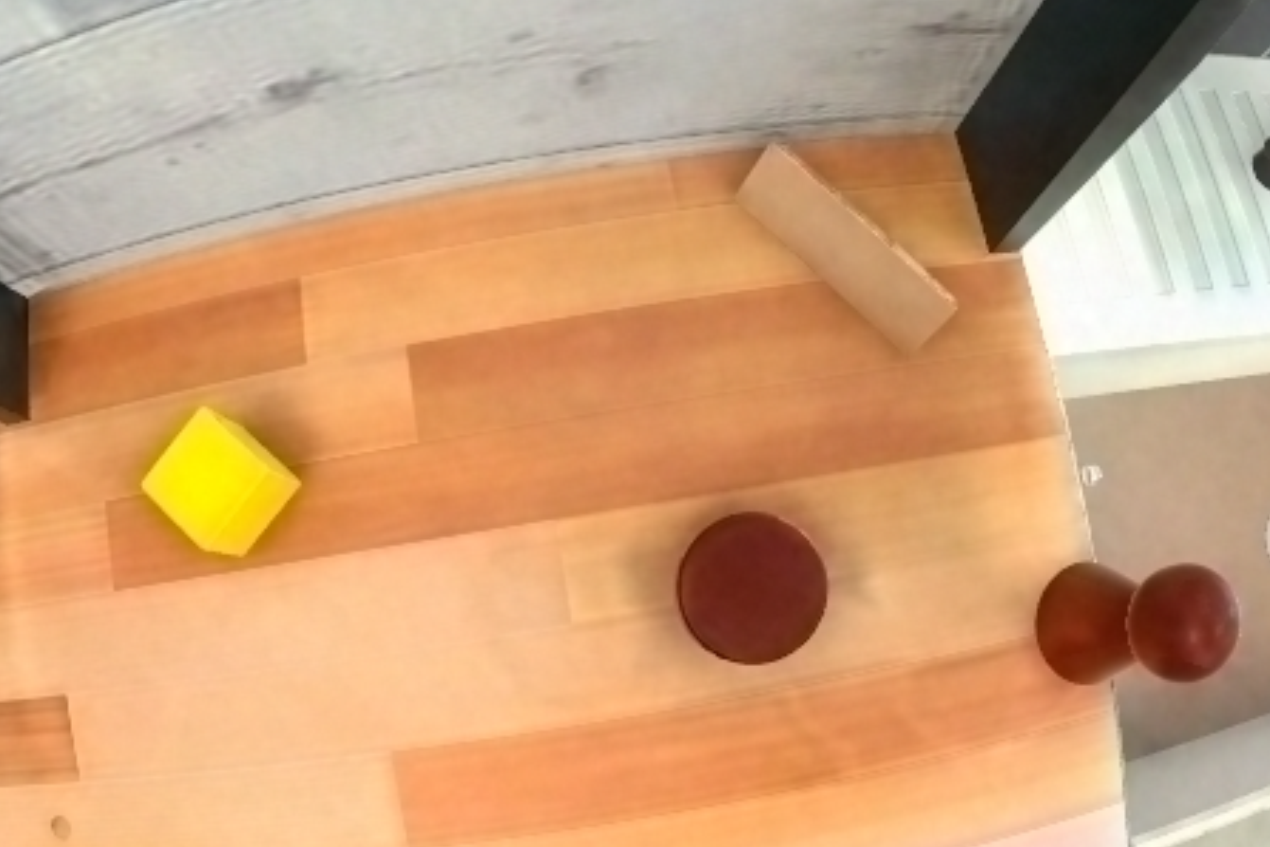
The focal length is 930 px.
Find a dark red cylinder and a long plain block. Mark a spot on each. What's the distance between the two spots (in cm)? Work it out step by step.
Dark red cylinder: pixel (748, 578), depth ≈ 25.0 cm
Long plain block: pixel (848, 240), depth ≈ 26.4 cm
Offset across the image ≈ 10.4 cm
Depth offset = 26.4 − 25.0 = 1.4 cm
Straight-line distance = √(offset across the image² + depth offset²) = √(10.4² + 1.4²) = 10.5 cm
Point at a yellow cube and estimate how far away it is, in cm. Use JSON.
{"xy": [214, 495], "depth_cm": 23.9}
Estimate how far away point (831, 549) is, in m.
0.268
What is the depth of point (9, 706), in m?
0.260
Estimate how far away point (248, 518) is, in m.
0.251
